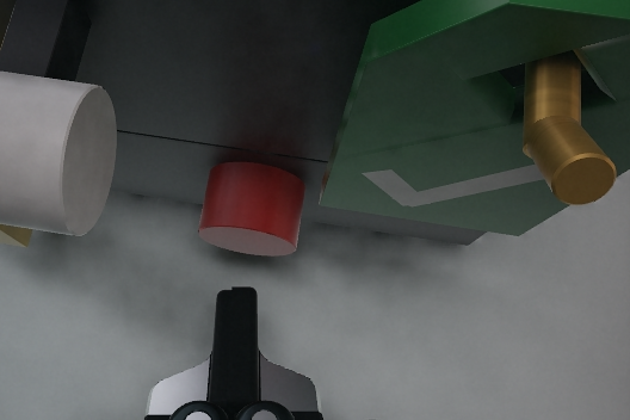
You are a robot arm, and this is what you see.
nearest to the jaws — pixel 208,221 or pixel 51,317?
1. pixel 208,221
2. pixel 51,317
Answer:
1.
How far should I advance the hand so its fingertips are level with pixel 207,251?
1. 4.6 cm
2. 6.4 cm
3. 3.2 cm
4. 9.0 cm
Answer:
3.
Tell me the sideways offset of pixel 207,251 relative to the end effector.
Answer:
1.0 cm left
